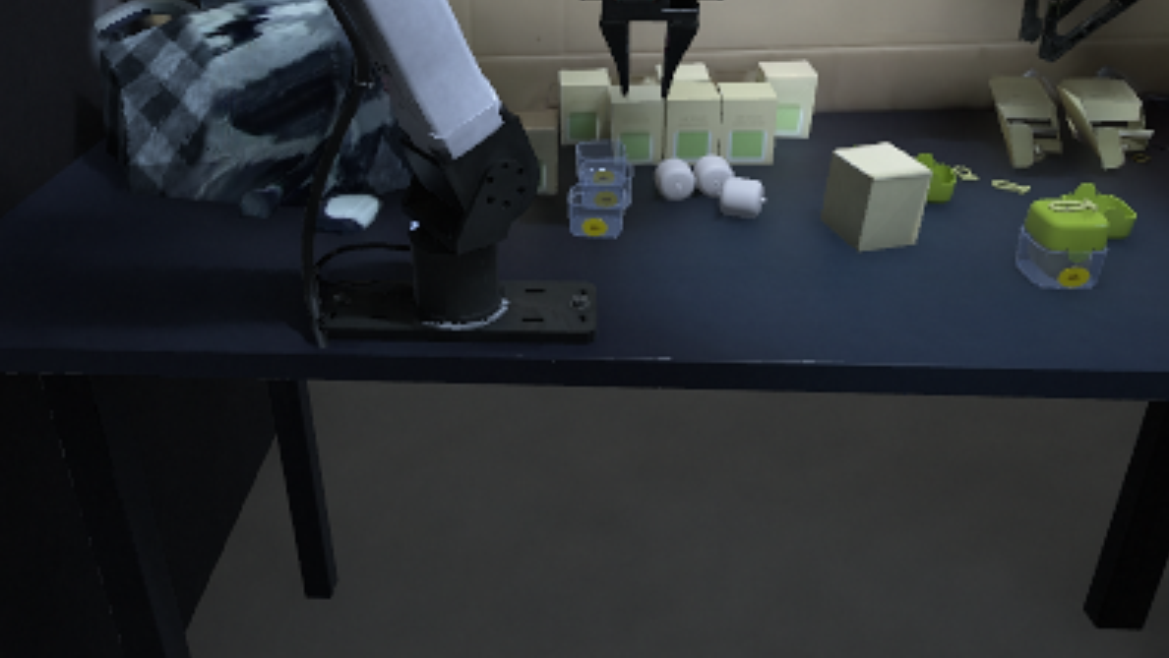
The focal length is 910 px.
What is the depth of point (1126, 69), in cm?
95.0
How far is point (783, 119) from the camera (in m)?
0.941
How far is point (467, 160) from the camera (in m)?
0.584
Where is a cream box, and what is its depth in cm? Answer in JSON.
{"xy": [866, 187], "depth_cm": 70.1}
